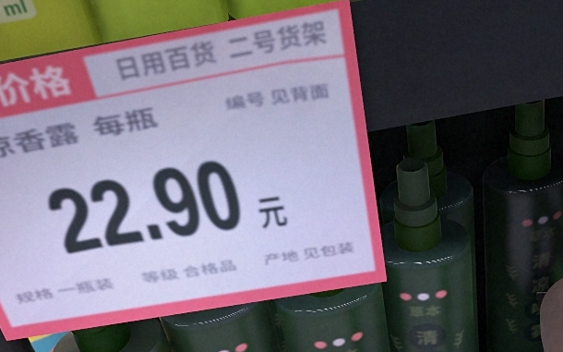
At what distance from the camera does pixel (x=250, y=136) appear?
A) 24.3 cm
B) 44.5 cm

A

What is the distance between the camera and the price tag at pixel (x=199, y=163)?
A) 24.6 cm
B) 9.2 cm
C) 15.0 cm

A

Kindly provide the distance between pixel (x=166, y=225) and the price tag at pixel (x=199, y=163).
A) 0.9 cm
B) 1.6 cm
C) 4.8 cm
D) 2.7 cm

D

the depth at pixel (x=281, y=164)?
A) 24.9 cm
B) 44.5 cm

A

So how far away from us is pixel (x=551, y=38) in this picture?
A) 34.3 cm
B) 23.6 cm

B

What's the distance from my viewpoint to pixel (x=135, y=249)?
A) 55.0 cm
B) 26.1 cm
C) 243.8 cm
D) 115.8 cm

B

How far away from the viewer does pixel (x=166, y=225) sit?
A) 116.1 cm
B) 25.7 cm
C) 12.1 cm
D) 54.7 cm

B

